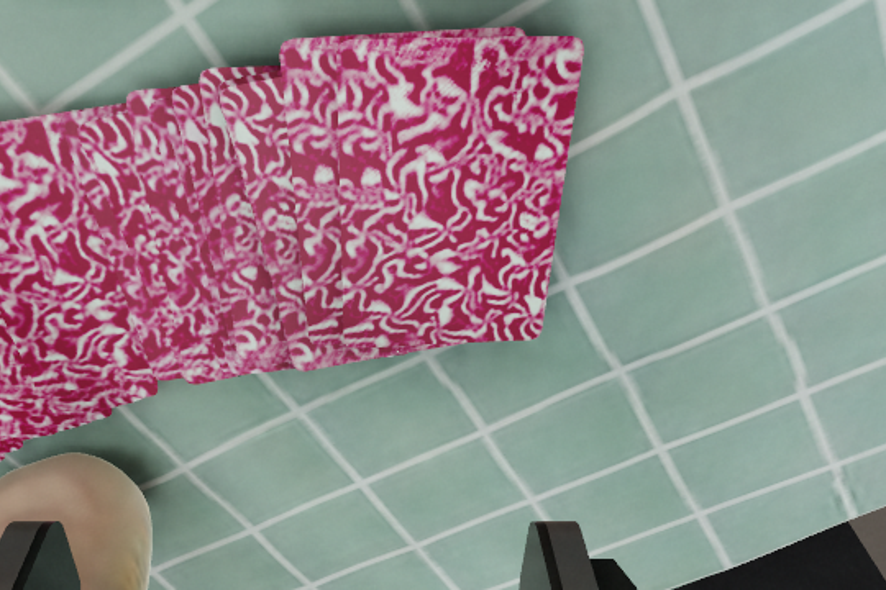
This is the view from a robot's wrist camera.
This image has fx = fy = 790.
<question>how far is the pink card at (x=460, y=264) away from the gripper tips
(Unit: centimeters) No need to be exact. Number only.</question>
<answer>10</answer>
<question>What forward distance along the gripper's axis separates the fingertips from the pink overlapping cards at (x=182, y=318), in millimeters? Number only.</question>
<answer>103</answer>
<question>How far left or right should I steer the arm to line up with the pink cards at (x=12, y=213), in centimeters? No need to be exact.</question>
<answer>8 to the left</answer>
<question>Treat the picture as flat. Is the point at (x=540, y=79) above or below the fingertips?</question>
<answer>Above</answer>
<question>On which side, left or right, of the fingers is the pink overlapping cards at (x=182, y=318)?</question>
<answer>left</answer>
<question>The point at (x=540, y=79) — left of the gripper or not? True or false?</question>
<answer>False</answer>
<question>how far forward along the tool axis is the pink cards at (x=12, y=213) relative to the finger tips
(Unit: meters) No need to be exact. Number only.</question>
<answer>0.10</answer>
